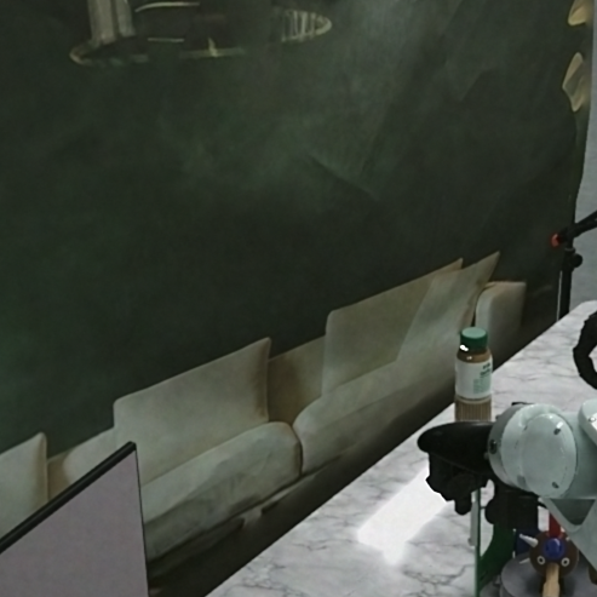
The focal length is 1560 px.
Give the range difference of the green-capped drink container located at <474, 389> relative to the brown spiky toy located at <567, 556>. 1.2ft
Give the range difference of the spot at pixel <534, 108> relative to the spot at pixel <262, 110>. 1.7ft
Give the range difference of the spot at pixel <259, 423> relative to the spot at pixel <555, 580>. 1.7ft
Compute the depth of the spot at pixel <340, 394> in camera coordinates. 8.2ft
Where along the depth axis is the spot at pixel <494, 39>, counting from the camera? 8.1ft
Distance from the green-capped drink container located at <474, 389> to the spot at pixel <534, 108>? 2.0ft
